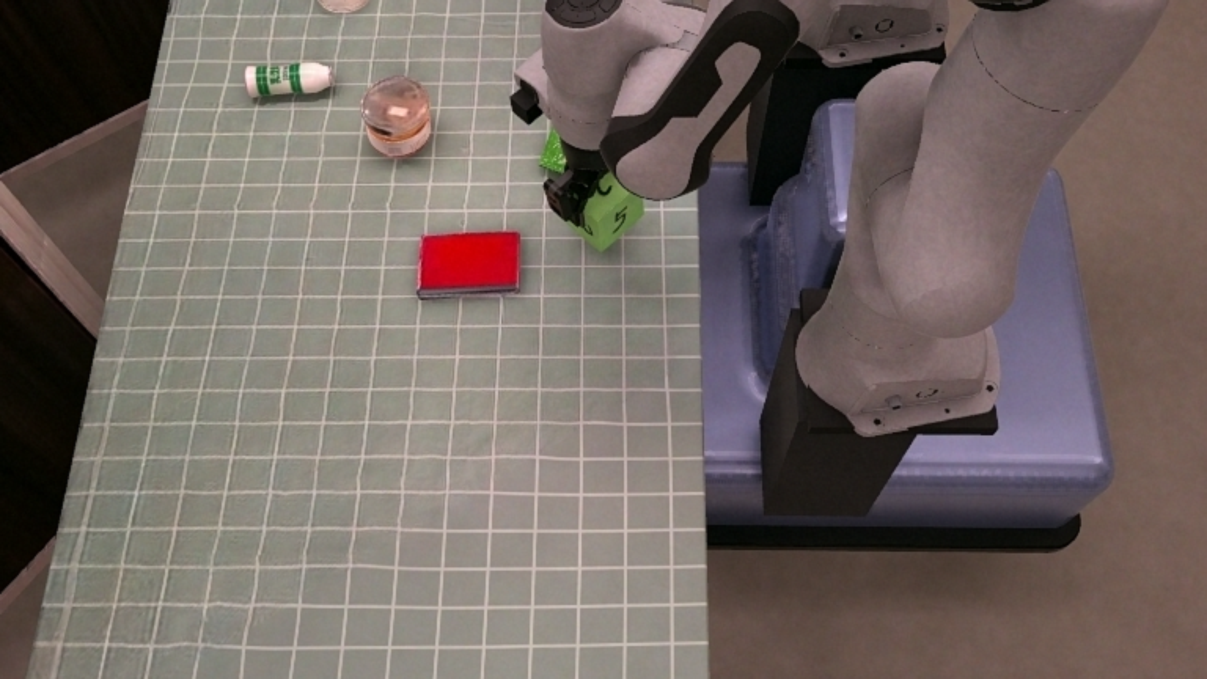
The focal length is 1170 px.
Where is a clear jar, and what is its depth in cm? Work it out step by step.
Pixel: (399, 145)
Edge pixels: (371, 144), (430, 133)
Size in pixels = √((430 − 371)² + (144 − 133)²) = 60 px
Physical size ≈ 7.3 cm
Depth = focal length × physical size ÷ size in pixels = 1170 × 7.3 ÷ 60 = 142.3 cm
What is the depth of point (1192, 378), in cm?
209.8
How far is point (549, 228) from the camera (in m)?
1.41
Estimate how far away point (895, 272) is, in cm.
96.1
